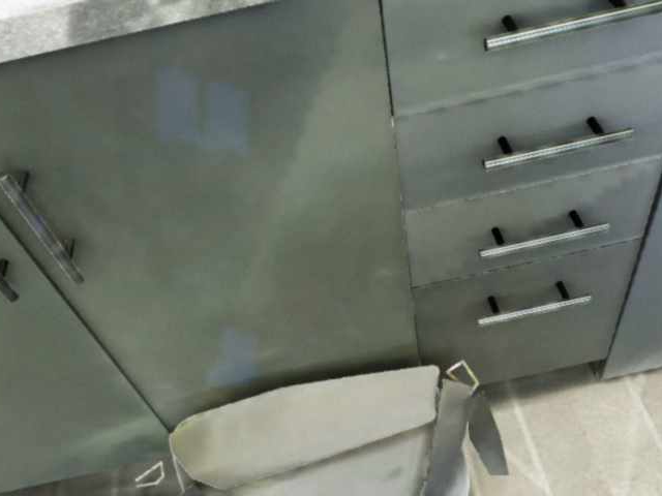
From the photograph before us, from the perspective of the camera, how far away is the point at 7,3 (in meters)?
0.514

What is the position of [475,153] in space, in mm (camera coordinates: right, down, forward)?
(153, -100, 694)

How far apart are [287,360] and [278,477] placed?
0.554 ft

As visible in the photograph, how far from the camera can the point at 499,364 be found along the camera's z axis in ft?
3.382

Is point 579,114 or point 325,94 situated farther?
point 579,114

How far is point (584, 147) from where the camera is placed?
658mm

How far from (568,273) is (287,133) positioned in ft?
1.506

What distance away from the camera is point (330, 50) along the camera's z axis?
1.888ft

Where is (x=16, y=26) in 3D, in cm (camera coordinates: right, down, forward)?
(-24.2, -17.0, 50.4)

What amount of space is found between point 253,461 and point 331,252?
340 millimetres

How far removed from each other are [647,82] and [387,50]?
10.90 inches

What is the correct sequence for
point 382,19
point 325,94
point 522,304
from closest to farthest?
1. point 382,19
2. point 325,94
3. point 522,304

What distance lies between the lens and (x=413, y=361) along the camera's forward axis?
0.983 meters

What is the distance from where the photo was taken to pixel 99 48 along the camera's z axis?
0.543 metres

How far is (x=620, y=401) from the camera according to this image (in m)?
1.117

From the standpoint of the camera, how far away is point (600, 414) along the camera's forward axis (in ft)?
3.634

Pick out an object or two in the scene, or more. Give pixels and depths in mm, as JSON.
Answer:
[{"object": "drawer", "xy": [528, 226], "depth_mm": 794}]

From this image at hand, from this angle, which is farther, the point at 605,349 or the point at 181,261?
the point at 605,349
